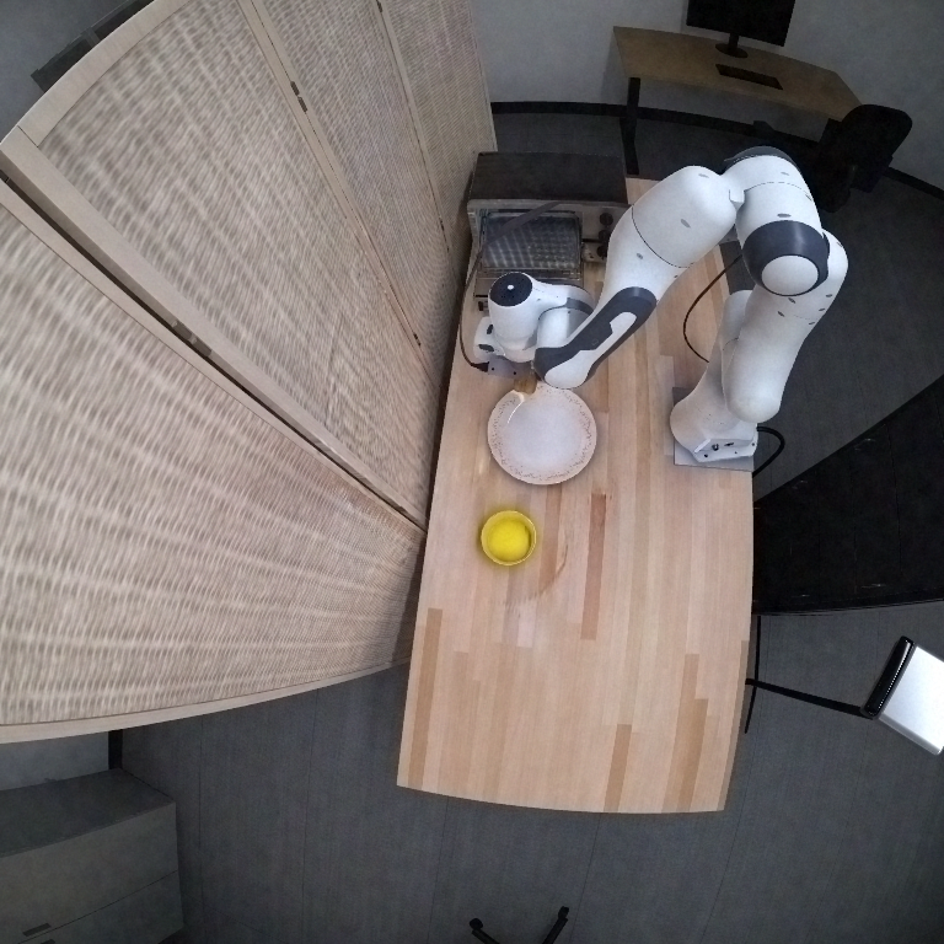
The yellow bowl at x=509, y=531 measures 11.8 cm across.
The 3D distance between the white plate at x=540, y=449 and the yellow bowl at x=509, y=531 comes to 20.5 cm.
